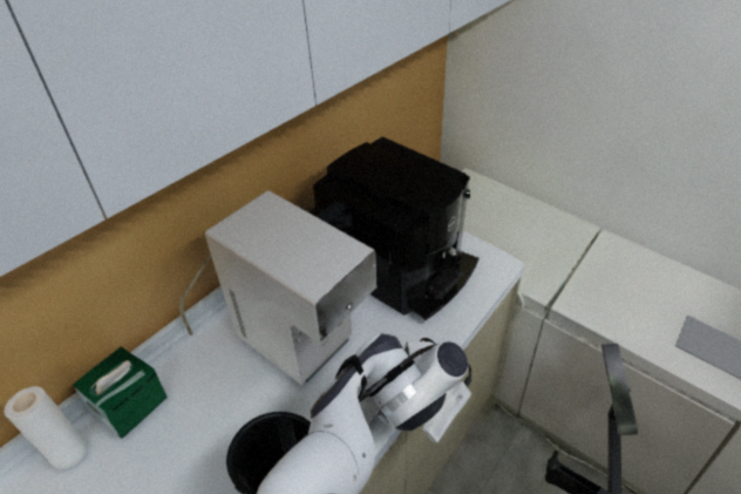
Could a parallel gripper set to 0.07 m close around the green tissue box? No.
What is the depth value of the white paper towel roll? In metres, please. 1.091 m.
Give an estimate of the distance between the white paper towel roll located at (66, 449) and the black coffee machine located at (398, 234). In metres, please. 0.798 m.
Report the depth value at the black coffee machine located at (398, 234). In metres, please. 1.295 m.
